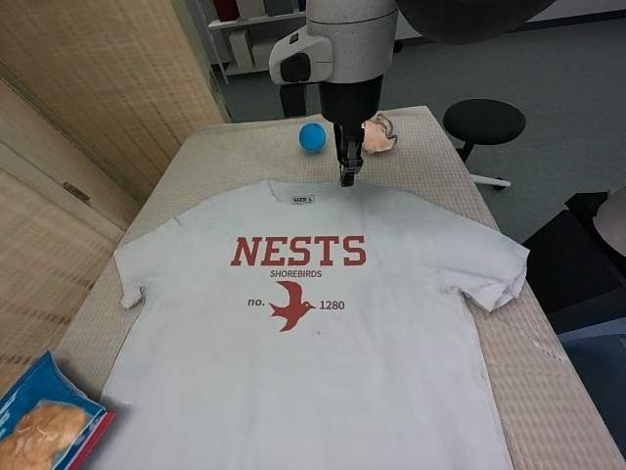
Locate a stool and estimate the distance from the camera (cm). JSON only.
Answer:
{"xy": [463, 117], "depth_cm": 105.3}

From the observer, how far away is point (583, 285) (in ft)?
1.19

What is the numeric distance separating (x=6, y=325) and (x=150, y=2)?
684mm

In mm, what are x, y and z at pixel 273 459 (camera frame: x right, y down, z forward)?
(-43, 245, 244)

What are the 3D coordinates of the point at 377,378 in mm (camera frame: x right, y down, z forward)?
(79, 177, 276)

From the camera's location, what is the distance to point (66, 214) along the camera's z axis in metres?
0.38

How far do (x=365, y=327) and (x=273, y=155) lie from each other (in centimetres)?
45.4

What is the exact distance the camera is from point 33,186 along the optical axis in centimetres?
33.8

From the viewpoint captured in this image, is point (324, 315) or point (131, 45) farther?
point (131, 45)

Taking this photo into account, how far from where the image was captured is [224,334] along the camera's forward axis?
0.33 m

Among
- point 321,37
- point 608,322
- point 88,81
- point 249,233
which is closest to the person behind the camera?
point 321,37

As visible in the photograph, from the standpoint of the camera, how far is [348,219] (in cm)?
42.1

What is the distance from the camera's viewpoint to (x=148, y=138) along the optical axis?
736mm

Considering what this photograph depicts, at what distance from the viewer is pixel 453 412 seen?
250mm

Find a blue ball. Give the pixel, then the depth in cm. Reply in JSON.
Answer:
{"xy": [315, 141], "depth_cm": 51.1}

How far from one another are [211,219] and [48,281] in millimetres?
271

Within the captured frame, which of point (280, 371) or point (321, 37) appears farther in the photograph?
point (280, 371)

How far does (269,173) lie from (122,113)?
0.53m

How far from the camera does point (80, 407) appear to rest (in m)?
0.26
